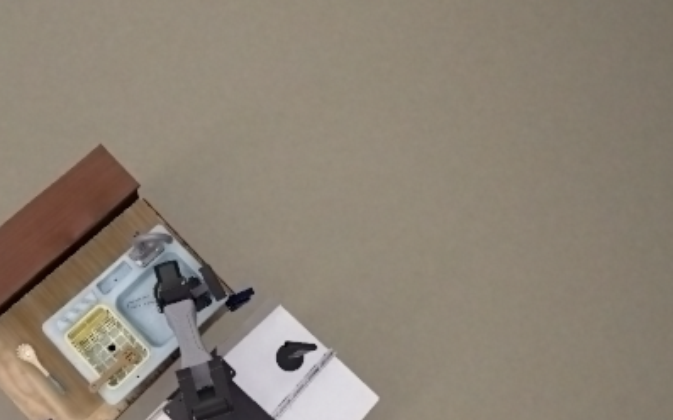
1. Straight-line distance, the yellow dish rack at (78, 327) to the point at (78, 300)? Round it. Say it as you would aloud.
seven centimetres
2. How far away does the point at (146, 236) sit from the point where this was shot? Round it. Say it as you would aloud.
one hundred forty-five centimetres
3. is the blue toy sink at (124, 273) behind the point at (204, 353) depth-wise
Reply YES or NO.
YES
4. Compute the norm of the vector from the point at (189, 324) to the blue toy sink at (124, 273). Round it. Say it as you would aloud.
forty-one centimetres
5. How far does the camera sit from the yellow dish rack at (78, 327)? Round it. Say it as you would aloud.
one hundred fifty-two centimetres
